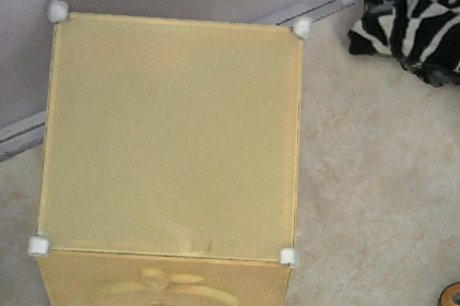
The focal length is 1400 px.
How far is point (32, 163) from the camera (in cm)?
230.1
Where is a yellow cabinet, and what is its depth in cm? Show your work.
Position in the image: (169, 107)
Edges: (41, 159), (298, 176)
Size in the image = sqrt((298 - 41)^2 + (176 - 159)^2) = 258 px
Actual size ≈ 35.5 cm
Distance from the camera = focal length * actual size / size in the image = 1400 * 35.5 / 258 = 192.6 cm
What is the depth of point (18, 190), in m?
2.28
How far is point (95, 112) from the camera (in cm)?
195.3
